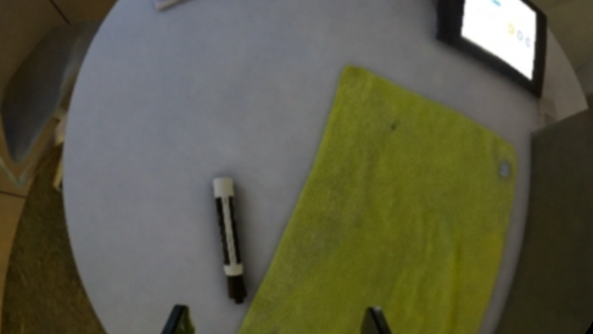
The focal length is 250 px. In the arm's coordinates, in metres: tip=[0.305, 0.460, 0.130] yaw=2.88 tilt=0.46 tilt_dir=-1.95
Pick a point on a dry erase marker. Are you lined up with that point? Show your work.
Dry erase marker: pixel (223, 183)
Spot straight below the gripper: (272, 266)
Error right in the picture ≈ -0.047 m
Error up in the picture ≈ 0.079 m
Picture right, in the arm's axes = (cos(yaw), sin(yaw)) = (cos(2.88), sin(2.88)) = (-0.966, 0.259)
Picture up, in the arm's axes = (-sin(yaw), cos(yaw)) = (-0.259, -0.966)
Move = error right * picture right + error up * picture up = -0.047 * (-0.966, 0.259) + 0.079 * (-0.259, -0.966) = (0.025, -0.088) m
Goal = tip + move = (0.305, 0.460) + (0.025, -0.088) = (0.330, 0.372) m
Distance to move = sqrt(0.025^2 + (-0.088)^2) = 0.091 m
Lined up (within 0.02 m)? 0.091 >= 0.02, so no
